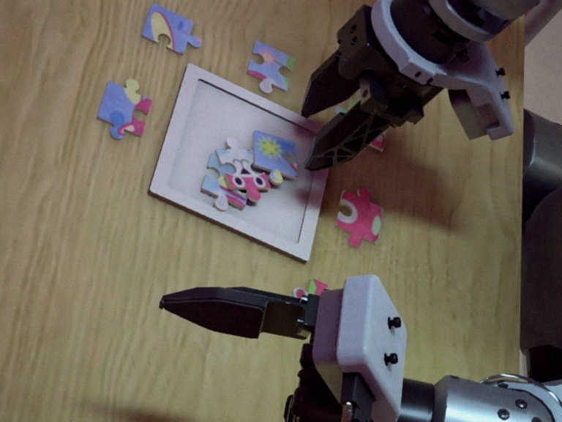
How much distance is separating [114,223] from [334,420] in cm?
24.7

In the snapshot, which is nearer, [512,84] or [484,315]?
[484,315]

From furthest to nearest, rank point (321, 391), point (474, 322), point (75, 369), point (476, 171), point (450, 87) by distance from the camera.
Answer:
point (476, 171) > point (474, 322) > point (450, 87) > point (75, 369) > point (321, 391)

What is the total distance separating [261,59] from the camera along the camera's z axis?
3.513ft

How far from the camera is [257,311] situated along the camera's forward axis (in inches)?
31.63

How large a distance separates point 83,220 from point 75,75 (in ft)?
0.344

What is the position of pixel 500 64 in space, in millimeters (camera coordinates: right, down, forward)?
(161, -107, 1174)

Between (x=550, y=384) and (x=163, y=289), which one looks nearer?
(x=550, y=384)

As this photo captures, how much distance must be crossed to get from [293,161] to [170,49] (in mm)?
108

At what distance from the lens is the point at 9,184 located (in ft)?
3.056

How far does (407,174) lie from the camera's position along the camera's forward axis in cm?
107.7

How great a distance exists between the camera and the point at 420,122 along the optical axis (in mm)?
1107

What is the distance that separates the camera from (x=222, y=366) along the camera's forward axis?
93.2 cm

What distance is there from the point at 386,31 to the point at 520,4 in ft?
0.263

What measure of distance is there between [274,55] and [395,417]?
0.394 m

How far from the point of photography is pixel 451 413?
76.2cm

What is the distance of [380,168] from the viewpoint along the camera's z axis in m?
1.068

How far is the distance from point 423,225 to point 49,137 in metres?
0.259

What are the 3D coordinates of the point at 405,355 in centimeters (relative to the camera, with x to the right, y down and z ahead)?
(7.8, 9.0, 99.6)

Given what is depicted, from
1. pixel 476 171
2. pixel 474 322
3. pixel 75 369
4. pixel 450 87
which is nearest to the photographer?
pixel 75 369

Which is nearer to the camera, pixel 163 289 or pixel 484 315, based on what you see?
pixel 163 289

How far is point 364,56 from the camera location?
3.065 ft

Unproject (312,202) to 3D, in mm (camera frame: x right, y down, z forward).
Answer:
(20, -5, 1020)
